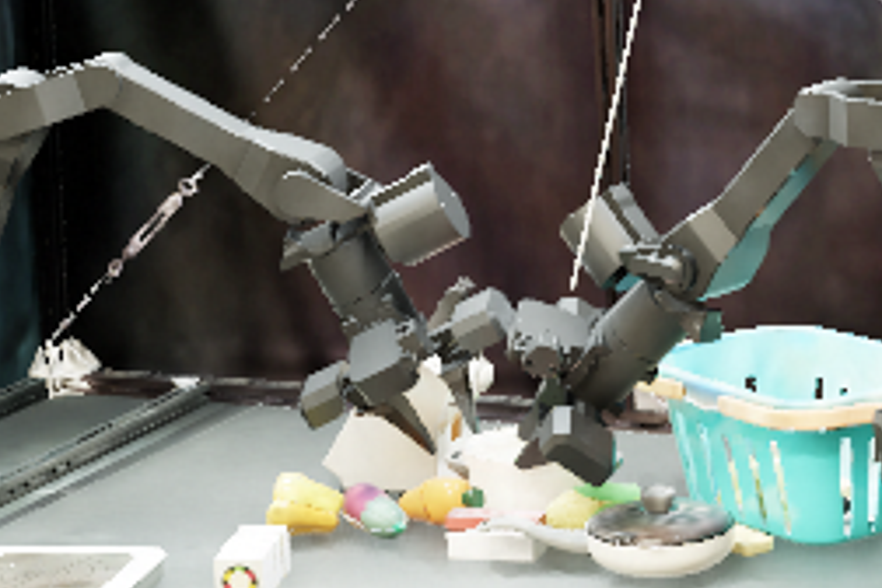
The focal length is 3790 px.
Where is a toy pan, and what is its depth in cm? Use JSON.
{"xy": [712, 554], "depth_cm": 294.3}
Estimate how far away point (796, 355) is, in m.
3.19
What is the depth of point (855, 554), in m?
2.99
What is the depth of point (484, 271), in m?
3.44
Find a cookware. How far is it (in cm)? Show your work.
Location: (624, 526)
Endpoints: (588, 518), (735, 518)
Span in pixels = 735 − 588 = 147 px
Real span ≈ 11.5 cm
Depth = focal length × real span ÷ span in pixels = 3790 × 11.5 ÷ 147 = 296.5 cm
